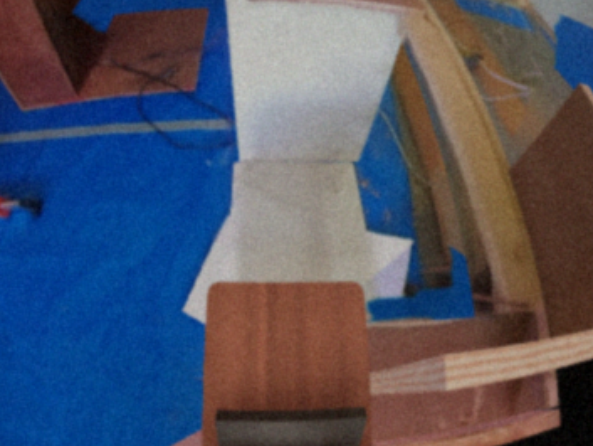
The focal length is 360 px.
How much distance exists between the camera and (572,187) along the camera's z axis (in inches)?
10.33

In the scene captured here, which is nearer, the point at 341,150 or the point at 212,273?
the point at 212,273

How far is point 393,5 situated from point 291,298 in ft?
1.954

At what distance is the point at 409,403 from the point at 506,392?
0.098 meters

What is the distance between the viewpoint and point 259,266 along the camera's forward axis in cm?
88.3

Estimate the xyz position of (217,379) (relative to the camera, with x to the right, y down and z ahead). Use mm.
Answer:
(-18, 37, 78)

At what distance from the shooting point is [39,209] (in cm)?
92.7

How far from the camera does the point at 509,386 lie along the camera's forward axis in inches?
10.28

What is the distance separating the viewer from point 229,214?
3.131ft

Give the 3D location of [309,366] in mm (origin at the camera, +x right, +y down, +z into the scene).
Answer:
(4, 34, 81)

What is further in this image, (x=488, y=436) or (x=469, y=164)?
(x=469, y=164)

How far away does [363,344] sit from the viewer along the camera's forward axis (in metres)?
0.085

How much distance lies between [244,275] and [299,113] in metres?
0.431

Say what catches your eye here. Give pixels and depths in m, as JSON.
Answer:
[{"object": "wooden structure", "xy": [325, 53], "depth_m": 0.725}, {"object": "reddish wooden block", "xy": [256, 398], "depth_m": 0.077}]

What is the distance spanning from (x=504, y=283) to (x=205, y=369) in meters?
0.373

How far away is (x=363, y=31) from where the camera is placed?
674mm

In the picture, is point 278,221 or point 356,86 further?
point 278,221

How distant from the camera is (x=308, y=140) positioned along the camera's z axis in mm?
1000
